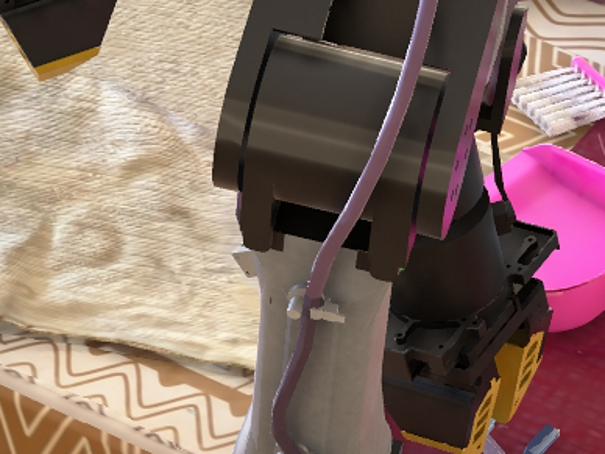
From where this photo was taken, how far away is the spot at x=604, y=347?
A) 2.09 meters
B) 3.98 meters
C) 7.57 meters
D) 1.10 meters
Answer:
A) 2.09 meters
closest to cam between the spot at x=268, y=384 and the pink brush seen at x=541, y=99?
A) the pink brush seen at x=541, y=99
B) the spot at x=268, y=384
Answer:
B) the spot at x=268, y=384
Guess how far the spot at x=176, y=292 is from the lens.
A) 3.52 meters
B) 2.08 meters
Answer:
B) 2.08 meters
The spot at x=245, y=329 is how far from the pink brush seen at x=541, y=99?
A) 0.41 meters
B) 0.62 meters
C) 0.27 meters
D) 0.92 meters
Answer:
C) 0.27 meters
